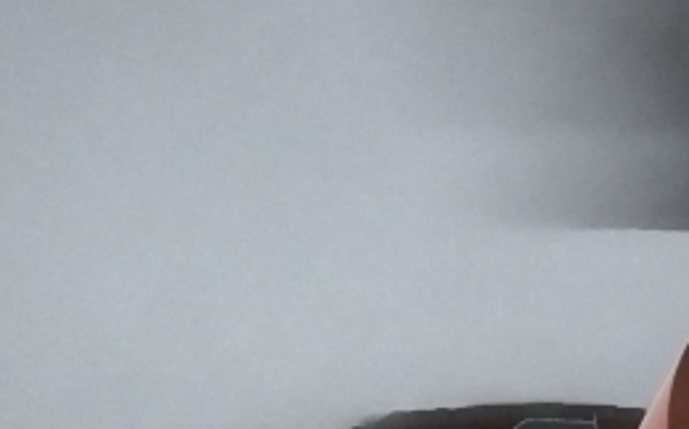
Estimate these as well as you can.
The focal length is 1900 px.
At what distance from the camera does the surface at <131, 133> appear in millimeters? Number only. 191
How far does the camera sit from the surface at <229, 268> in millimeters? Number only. 209
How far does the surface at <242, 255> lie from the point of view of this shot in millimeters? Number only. 207
